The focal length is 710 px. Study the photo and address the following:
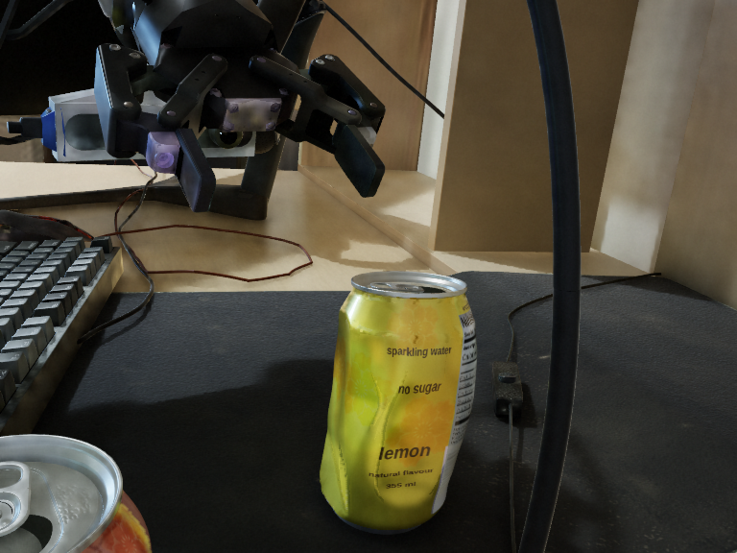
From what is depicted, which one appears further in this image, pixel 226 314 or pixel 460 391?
pixel 226 314

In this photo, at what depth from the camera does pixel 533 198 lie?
822 mm

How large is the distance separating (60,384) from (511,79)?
550mm

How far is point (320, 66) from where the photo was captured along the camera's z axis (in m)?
0.409

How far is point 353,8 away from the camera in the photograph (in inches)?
50.11

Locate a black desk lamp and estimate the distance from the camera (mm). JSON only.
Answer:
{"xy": [538, 524], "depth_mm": 189}

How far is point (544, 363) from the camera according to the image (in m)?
0.524

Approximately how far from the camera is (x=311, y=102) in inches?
15.07

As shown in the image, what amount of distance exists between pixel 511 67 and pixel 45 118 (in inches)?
19.72

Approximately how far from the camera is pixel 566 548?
0.340 metres

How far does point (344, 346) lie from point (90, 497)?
174mm

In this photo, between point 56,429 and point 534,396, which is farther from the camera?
point 534,396

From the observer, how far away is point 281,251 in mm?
806

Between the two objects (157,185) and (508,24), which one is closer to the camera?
(508,24)

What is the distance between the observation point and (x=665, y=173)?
845mm

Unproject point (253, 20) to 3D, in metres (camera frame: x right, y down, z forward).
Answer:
(-0.064, -0.143, 0.395)

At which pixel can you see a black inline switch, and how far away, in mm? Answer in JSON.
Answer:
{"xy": [508, 381], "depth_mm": 472}

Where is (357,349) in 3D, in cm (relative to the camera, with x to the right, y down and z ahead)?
(-0.5, 3.2, 30.9)

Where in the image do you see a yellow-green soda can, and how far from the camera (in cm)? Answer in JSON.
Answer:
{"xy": [429, 401], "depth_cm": 30.9}

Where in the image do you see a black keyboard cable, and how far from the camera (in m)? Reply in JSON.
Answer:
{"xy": [148, 277], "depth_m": 0.664}

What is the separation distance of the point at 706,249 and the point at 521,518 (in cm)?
48.0
